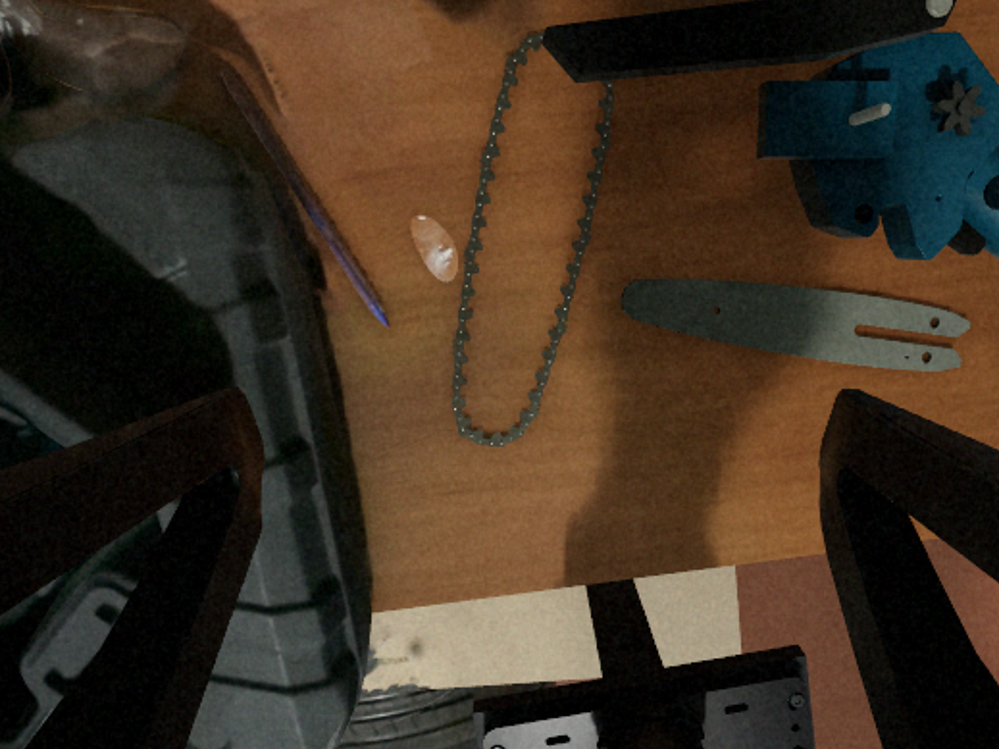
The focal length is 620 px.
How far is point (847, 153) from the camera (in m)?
0.247
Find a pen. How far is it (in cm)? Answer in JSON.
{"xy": [237, 95], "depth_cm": 31.1}
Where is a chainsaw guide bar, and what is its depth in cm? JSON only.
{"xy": [788, 310], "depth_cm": 34.5}
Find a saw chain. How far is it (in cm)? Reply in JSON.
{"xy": [549, 355], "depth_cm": 34.4}
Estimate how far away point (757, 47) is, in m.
0.226
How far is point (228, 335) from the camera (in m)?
0.272
